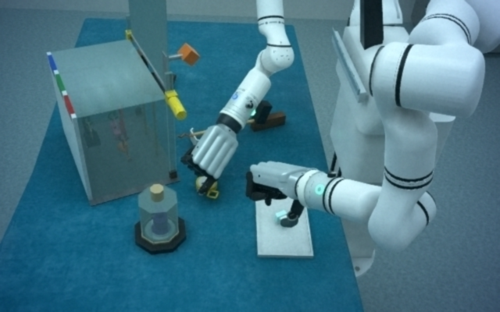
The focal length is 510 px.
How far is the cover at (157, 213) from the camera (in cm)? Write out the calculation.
True size ≈ 7.1 cm
Edges: (140, 215), (178, 212)
Size in the image = √((178 − 140)² + (215 − 212)²) = 38 px
Depth = focal length × true size ÷ size in the image = 510 × 7.1 ÷ 38 = 95.3 cm
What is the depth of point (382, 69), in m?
0.528
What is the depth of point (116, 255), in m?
0.988
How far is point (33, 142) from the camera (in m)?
2.309
